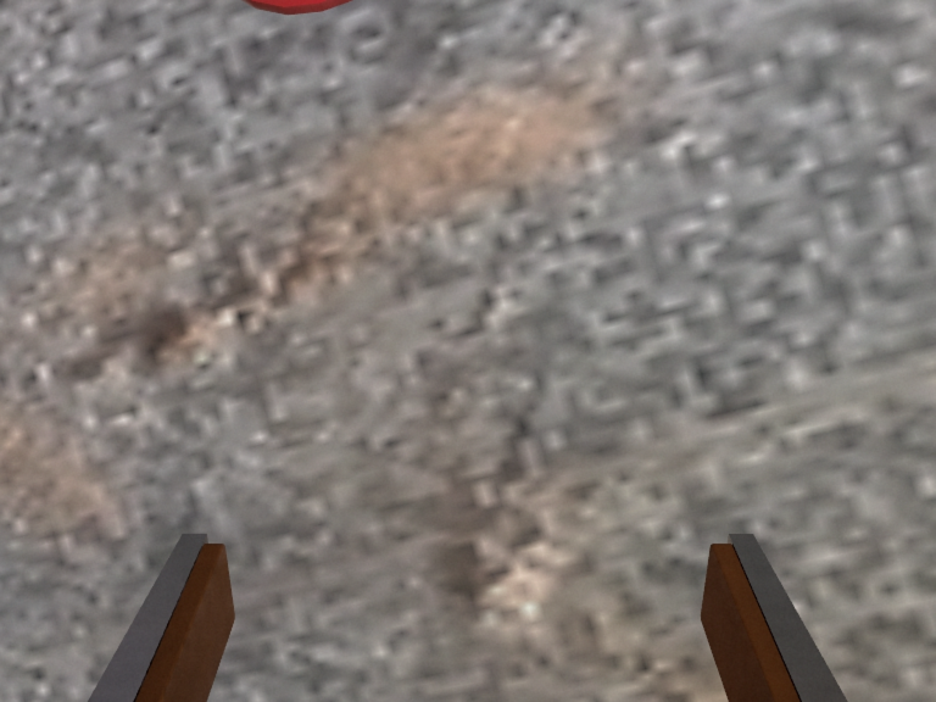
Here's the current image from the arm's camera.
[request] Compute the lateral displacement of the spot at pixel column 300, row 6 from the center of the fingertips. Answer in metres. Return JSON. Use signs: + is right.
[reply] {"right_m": -0.03}
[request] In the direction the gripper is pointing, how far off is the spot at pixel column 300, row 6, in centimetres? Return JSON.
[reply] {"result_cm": 5}
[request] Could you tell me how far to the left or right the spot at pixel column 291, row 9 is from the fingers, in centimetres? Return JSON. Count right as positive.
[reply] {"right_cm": -3}
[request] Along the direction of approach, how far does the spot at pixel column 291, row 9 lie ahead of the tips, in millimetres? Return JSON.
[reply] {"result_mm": 55}
